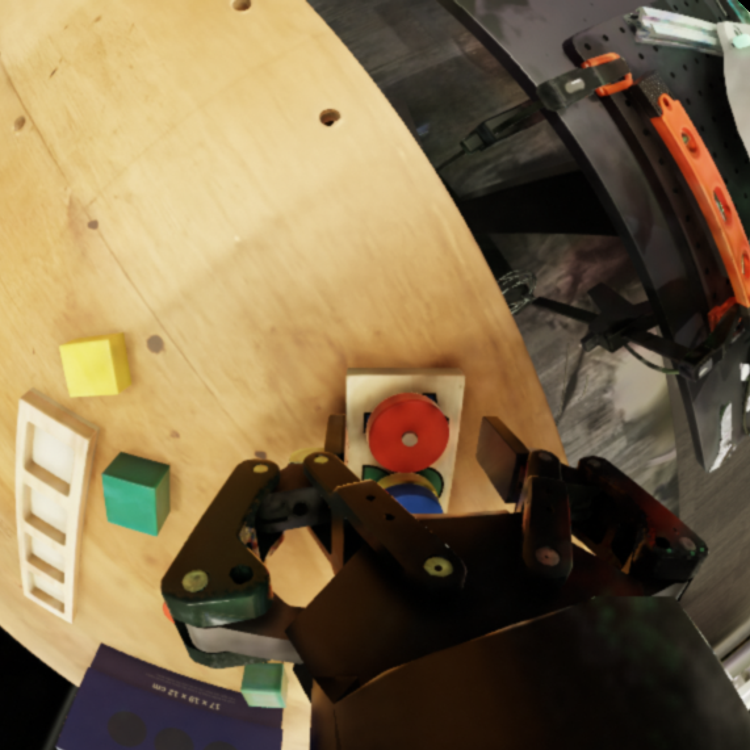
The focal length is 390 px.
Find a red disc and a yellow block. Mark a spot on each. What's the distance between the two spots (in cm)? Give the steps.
Red disc: at (386, 435), depth ≈ 17.0 cm
Yellow block: at (93, 357), depth ≈ 15.7 cm
Gap across the image ≈ 14.1 cm
Depth gap = 17.0 − 15.7 = 1.3 cm
Straight-line distance = √(gap across the image² + depth gap²) = √(14.1² + 1.3²) = 14.2 cm
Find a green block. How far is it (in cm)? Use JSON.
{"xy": [132, 480], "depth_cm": 17.8}
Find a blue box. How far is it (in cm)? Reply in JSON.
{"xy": [216, 749], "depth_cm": 24.6}
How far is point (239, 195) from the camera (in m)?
0.145
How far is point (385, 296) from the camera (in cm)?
16.6
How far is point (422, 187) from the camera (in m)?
0.146
